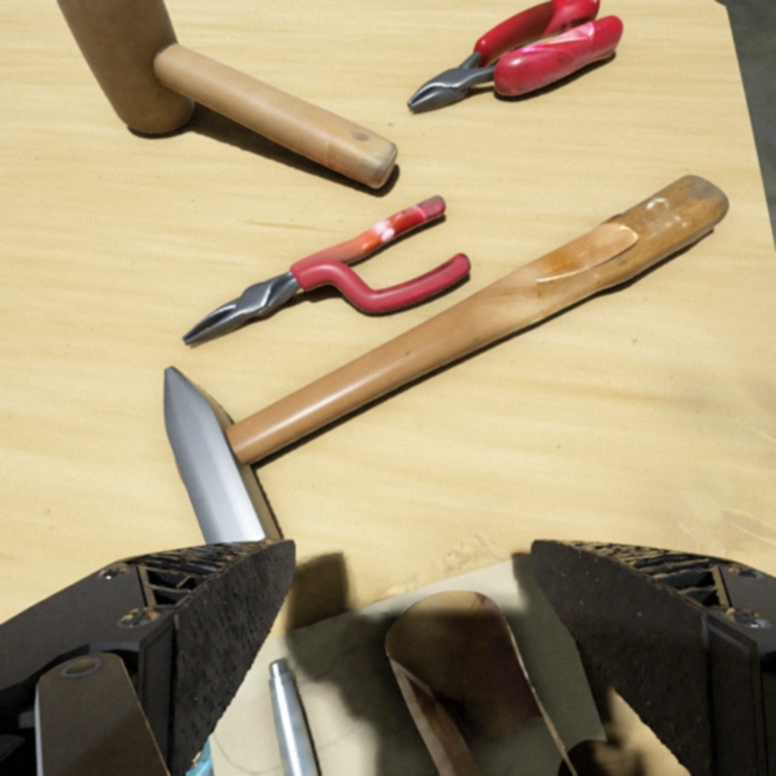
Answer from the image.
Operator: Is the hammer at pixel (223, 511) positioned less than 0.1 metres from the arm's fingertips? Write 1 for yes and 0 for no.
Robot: 1
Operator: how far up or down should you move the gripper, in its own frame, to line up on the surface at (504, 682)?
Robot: down 0.060 metres
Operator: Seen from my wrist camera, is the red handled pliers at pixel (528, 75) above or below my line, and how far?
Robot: up 0.272 metres
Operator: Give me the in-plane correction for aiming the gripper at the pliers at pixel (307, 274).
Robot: left 0.051 metres; up 0.121 metres
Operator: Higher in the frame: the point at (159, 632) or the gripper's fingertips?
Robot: the gripper's fingertips
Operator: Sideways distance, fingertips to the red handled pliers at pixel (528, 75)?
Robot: right 0.086 metres
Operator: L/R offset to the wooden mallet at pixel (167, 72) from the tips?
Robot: left 0.144 metres
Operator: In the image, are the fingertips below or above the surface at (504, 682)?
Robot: above
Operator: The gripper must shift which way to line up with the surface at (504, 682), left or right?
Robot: right
